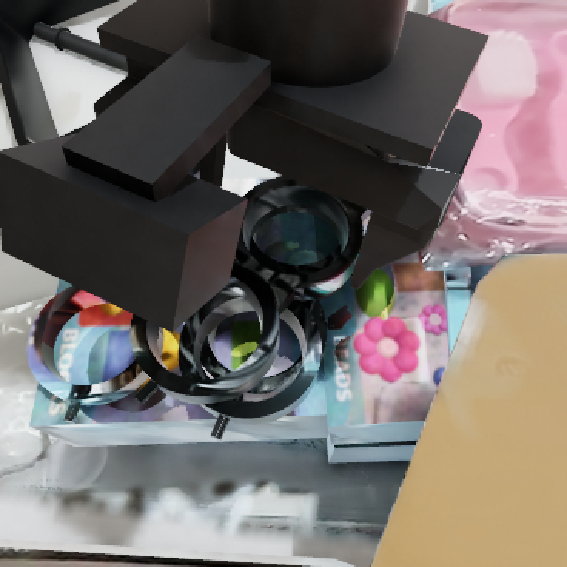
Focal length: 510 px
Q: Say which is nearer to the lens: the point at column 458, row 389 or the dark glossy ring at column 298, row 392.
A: The point at column 458, row 389, by the look of it.
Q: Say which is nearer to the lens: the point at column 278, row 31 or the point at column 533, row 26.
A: The point at column 278, row 31, by the look of it.
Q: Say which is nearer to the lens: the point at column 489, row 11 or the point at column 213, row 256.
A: The point at column 213, row 256, by the look of it.
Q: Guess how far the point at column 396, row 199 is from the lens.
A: Around 14.8 cm.
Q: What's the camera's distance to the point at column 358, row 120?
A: About 13.4 cm from the camera.
